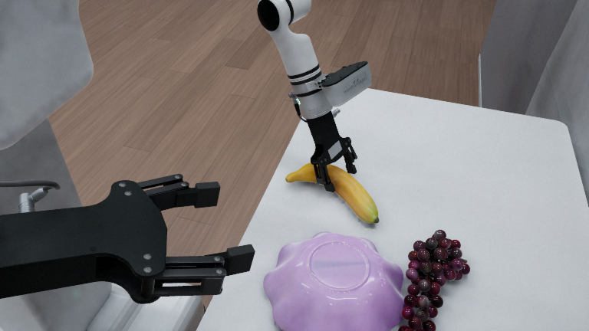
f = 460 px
* **depth of the spot at (512,73) (millimetres):** 1856
* **the spot at (27,251)-the dark red grapes at (421,253) closer to camera:** spot at (27,251)
* **the yellow banana at (350,196) camera range (millimetres):** 849
* **distance from camera to the spot at (570,257) (millimetres):** 788
* **the spot at (547,49) or the spot at (394,305) nearer camera:** spot at (394,305)
